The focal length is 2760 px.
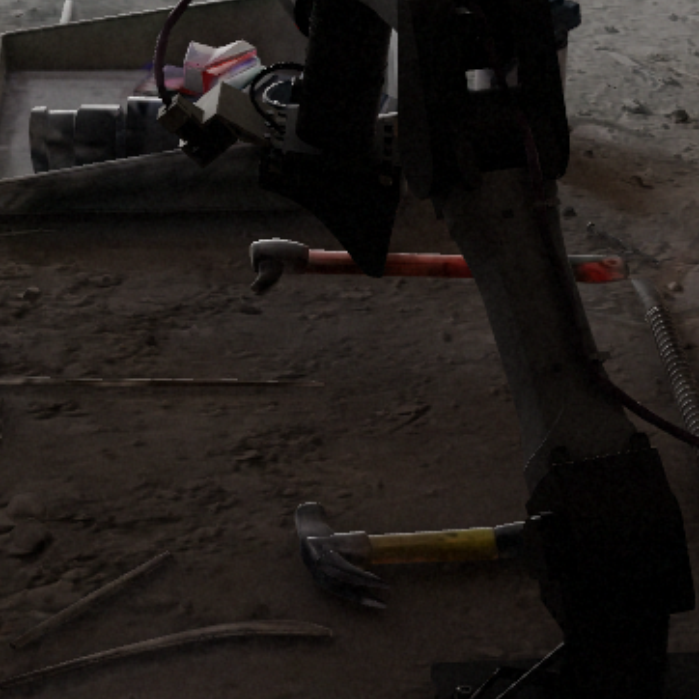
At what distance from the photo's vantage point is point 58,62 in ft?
7.955

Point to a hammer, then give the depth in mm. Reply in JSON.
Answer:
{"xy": [273, 251], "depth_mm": 2001}

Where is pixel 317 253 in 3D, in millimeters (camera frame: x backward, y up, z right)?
(-2012, 70, -23)

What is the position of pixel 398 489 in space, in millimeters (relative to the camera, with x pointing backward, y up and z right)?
(-1871, -95, 33)

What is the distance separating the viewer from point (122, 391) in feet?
6.500

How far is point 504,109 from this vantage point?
1.681 m

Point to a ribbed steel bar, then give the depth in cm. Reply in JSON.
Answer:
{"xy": [684, 392], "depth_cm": 194.6}

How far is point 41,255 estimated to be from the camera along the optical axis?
7.087 feet

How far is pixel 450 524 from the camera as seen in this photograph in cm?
183.3

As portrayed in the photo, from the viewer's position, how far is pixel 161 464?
189.6 centimetres

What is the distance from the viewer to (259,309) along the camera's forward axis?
2.087 meters

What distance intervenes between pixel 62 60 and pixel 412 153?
79.3cm

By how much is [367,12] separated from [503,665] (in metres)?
0.490

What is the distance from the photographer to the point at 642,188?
227.7 cm
